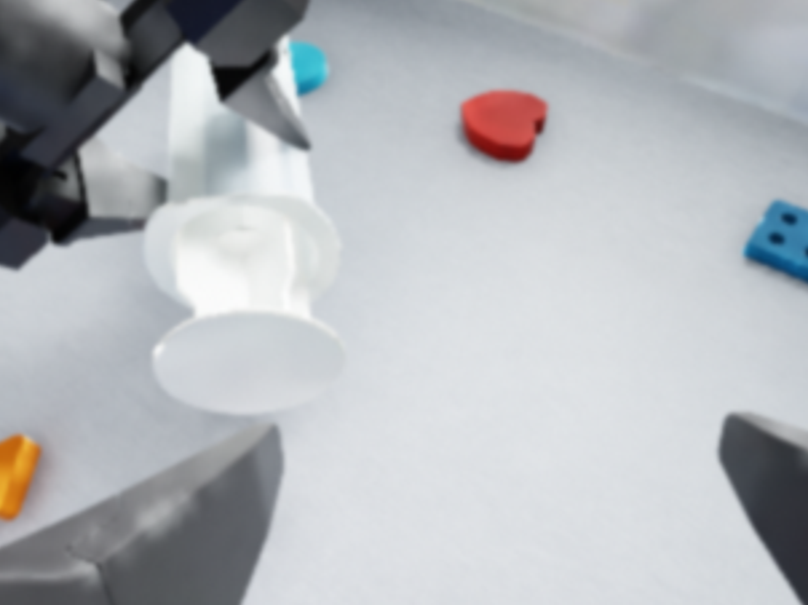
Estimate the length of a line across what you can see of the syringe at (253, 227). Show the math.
True size ≈ 7.7 cm
Edges: (145, 230), (334, 225)
Size in pixels = √((334 − 145)² + (230 − 225)²) = 189 px
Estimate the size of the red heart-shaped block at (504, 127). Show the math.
True size ≈ 5.7 cm
Edges: (463, 127), (543, 127)
Size in pixels = 543 − 463 = 80 px
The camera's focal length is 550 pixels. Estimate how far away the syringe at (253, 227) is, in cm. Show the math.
Distance = focal length × true size ÷ size in pixels = 550 × 7.7 ÷ 189 = 22.4 cm
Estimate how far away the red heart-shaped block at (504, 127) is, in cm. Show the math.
Distance = focal length × true size ÷ size in pixels = 550 × 5.7 ÷ 80 = 39.2 cm
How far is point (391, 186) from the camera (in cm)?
37.6
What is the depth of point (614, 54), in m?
0.44
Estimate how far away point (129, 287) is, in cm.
34.0
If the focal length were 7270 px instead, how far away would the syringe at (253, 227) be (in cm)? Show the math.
Distance = focal length × true size ÷ size in pixels = 7270 × 7.7 ÷ 189 = 296.2 cm
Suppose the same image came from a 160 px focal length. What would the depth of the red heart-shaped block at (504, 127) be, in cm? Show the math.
Distance = focal length × true size ÷ size in pixels = 160 × 5.7 ÷ 80 = 11.4 cm
